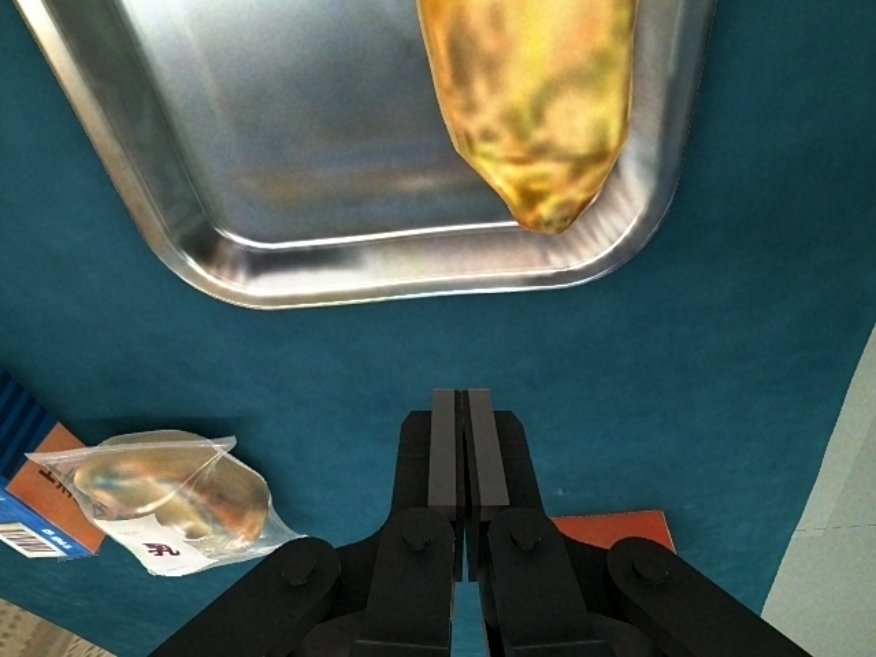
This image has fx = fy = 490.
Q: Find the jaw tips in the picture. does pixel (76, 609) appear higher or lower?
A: Pixel (76, 609) is lower in the picture.
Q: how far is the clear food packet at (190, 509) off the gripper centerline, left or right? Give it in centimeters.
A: Close to 13.7 cm left.
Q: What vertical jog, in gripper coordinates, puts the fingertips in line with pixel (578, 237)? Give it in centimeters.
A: The gripper should go 1.9 cm up.
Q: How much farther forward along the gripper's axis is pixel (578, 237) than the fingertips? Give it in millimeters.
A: About 87 mm, forward only.
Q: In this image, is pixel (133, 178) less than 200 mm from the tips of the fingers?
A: yes
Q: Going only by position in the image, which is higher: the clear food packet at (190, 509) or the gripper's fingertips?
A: The gripper's fingertips are higher in the image.
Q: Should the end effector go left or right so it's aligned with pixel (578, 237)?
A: Hmm, right.
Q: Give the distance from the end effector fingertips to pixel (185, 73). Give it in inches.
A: 5.7 in away.
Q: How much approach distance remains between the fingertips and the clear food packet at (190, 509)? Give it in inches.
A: Close to 3.6 in.
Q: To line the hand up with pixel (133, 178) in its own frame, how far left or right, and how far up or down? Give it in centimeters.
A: It's 10.9 cm left and 4.2 cm up.
